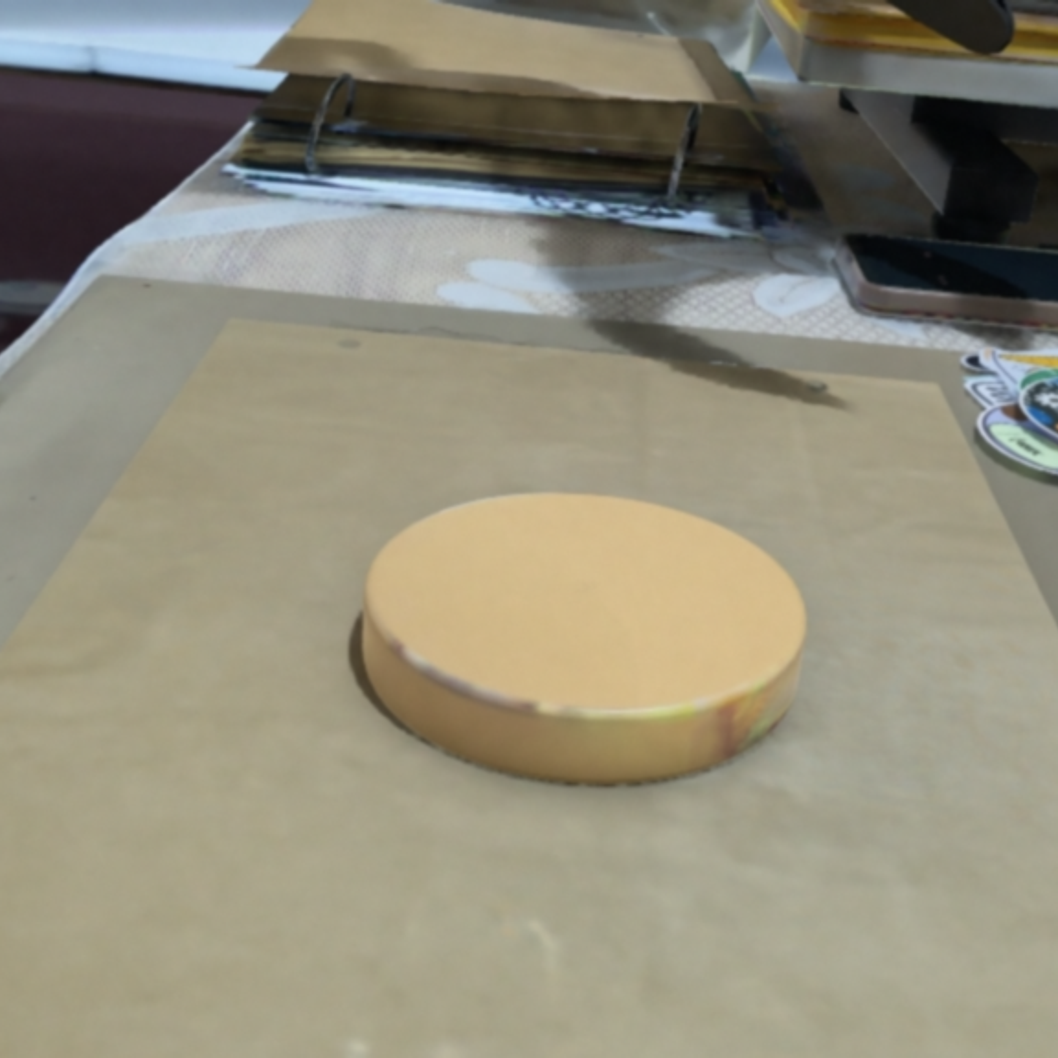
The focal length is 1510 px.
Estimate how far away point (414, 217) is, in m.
0.621
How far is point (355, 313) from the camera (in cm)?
50.7
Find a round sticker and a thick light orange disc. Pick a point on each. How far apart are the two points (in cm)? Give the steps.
Round sticker: at (1055, 410), depth ≈ 47.1 cm
Thick light orange disc: at (684, 610), depth ≈ 31.6 cm
Gap across the image ≈ 12.8 cm
Depth gap = 47.1 - 31.6 = 15.5 cm
Total distance = √(gap across the image² + depth gap²) = √(12.8² + 15.5²) = 20.1 cm
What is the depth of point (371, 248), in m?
0.579
